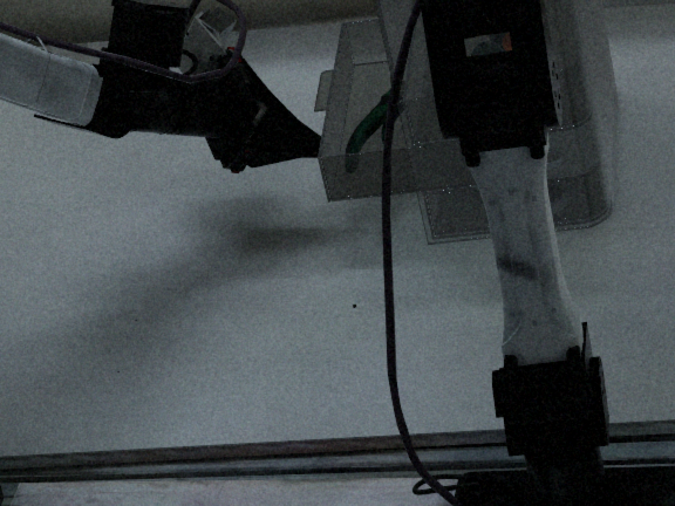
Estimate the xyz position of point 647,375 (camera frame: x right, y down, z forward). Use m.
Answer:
(0.271, 0.107, 2.682)

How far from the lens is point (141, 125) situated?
2802 millimetres

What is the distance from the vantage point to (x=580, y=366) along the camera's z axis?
2.44 m

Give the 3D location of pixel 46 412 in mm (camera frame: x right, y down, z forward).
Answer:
(-266, 146, 2811)

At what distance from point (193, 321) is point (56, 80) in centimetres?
29.8

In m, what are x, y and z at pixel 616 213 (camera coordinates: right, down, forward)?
(0.263, -0.037, 2.891)

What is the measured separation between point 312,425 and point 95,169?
20.94 inches

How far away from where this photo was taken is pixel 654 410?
2641mm

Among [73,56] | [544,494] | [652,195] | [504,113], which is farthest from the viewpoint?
[73,56]

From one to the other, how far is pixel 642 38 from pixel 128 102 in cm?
62.1

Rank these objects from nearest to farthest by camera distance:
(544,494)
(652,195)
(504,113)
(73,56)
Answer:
(504,113) → (544,494) → (652,195) → (73,56)

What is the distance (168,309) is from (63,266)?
0.488 feet

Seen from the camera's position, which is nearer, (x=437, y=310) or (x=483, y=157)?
(x=483, y=157)

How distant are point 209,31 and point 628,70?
45.0cm

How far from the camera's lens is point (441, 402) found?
2.71 meters

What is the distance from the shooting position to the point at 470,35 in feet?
7.79

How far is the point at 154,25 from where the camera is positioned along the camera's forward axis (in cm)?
282.1

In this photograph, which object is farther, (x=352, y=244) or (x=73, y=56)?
(x=73, y=56)

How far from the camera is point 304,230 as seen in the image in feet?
9.75

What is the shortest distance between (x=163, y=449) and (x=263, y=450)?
91mm

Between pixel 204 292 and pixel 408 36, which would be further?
pixel 204 292

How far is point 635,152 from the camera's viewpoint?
116.86 inches

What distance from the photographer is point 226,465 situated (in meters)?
2.72
